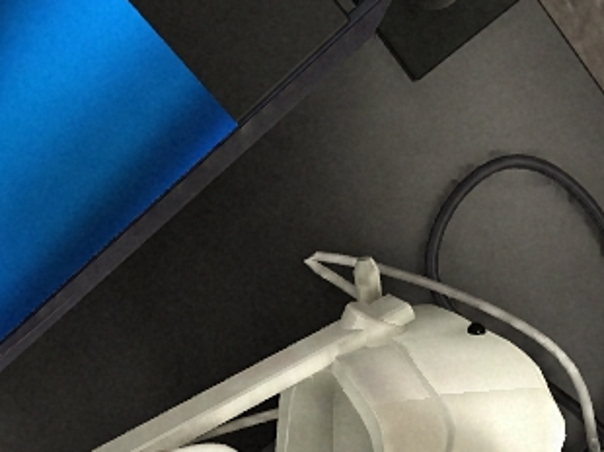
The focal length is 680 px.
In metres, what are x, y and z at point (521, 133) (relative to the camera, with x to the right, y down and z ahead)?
(0.093, -0.039, 0.287)

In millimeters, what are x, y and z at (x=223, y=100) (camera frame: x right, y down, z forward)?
(-23, -36, 198)

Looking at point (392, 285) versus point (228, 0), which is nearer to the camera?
point (228, 0)

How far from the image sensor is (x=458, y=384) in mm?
191

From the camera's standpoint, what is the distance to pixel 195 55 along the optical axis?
0.645 feet

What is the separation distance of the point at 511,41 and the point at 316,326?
0.478ft

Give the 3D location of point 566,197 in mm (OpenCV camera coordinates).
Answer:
(114, -12, 290)

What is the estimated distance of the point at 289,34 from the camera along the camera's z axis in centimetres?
19.6

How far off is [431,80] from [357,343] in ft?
0.419

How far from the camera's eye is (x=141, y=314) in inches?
11.63

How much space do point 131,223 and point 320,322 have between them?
11.9 centimetres

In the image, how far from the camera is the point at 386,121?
0.942 ft

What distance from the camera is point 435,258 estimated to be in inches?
11.19

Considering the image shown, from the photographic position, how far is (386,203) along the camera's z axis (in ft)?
0.953

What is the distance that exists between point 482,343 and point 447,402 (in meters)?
0.024

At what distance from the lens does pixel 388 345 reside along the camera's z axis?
21.2 centimetres

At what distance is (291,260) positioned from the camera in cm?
29.3

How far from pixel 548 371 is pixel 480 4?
0.160 m

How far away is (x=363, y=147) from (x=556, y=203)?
0.087 metres
